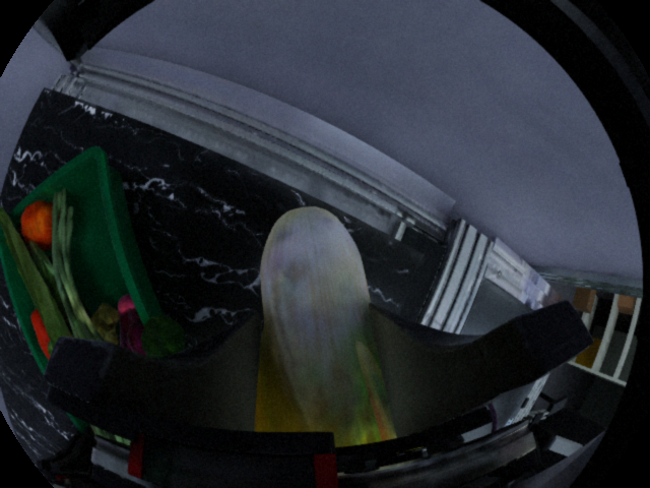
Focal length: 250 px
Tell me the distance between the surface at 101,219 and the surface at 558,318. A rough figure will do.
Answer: 38 cm
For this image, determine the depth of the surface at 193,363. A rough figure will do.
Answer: 6 cm
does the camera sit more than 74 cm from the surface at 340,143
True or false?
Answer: false
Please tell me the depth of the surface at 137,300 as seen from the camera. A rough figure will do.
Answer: 19 cm
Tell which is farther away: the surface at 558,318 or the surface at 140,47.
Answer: the surface at 140,47
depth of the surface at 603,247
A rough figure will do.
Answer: 19 cm
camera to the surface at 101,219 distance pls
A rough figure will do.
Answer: 22 cm
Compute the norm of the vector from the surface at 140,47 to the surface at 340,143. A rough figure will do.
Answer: 34 cm
